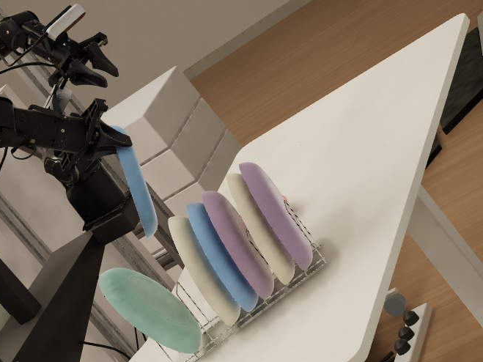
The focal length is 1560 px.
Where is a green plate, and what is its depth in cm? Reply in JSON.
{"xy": [179, 330], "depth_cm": 244.8}
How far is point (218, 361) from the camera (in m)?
2.430
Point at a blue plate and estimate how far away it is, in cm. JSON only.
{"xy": [135, 182], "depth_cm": 248.8}
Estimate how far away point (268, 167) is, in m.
3.120
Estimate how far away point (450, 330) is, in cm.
380.9
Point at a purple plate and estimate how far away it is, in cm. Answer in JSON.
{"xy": [249, 267], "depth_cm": 239.6}
